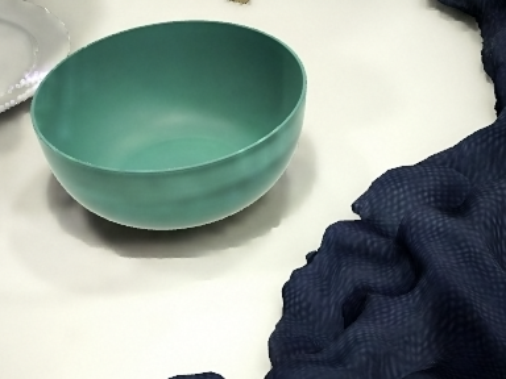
**What's the actual width of the teal bowl at x=181, y=83? Reply in plain English.**
Just about 17.2 centimetres.

**Along the viewing direction, how far away is the teal bowl at x=181, y=83? Reply in plain English.**
Looks like 102.5 centimetres.

